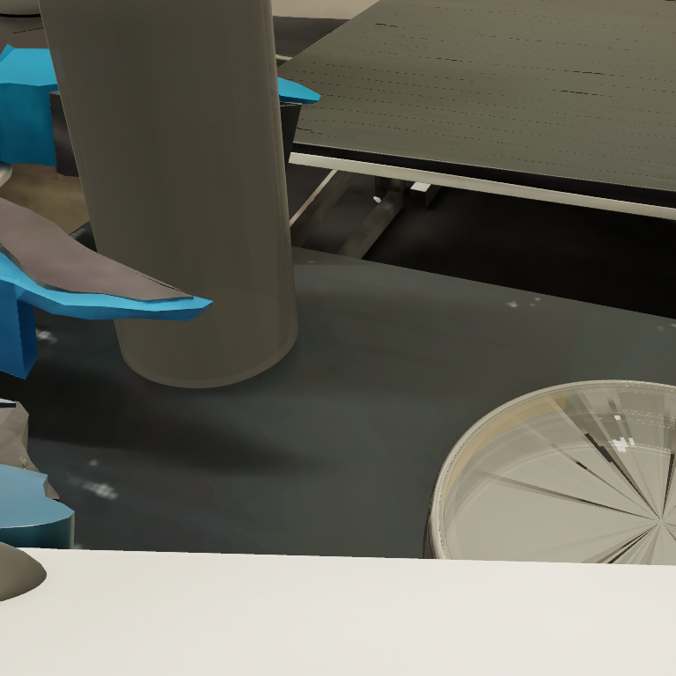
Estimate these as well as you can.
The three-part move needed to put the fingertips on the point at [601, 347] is 5 cm to the right, 1 cm up and 11 cm forward.
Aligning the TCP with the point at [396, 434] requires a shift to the left.
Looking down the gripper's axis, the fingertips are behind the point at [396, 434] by 8 cm.
